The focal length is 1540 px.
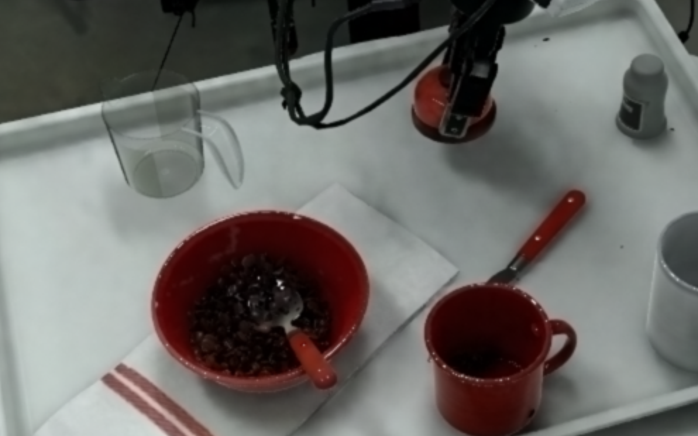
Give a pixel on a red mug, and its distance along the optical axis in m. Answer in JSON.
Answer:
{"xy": [460, 328], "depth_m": 1.156}

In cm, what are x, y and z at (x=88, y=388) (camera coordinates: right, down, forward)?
(-19.9, 13.0, 118.3)

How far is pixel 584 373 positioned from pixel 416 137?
283 millimetres

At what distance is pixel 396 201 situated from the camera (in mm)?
1297

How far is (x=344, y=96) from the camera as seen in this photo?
4.542 feet

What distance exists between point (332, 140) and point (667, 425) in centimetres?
39.3

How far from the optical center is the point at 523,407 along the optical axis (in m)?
1.116

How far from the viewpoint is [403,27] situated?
62.88 inches

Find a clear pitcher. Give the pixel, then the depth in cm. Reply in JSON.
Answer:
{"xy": [140, 127], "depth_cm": 133.2}

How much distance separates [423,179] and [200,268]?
218 mm

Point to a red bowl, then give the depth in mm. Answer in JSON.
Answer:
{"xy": [241, 237], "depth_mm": 1222}

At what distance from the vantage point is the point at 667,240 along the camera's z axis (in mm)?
1145

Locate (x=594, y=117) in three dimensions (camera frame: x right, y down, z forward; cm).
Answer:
(21.6, -8.8, 134.9)

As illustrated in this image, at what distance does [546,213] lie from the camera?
1278mm

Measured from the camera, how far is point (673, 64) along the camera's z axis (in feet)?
4.480

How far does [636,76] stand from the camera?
128.8cm

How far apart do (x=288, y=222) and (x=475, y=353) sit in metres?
0.180
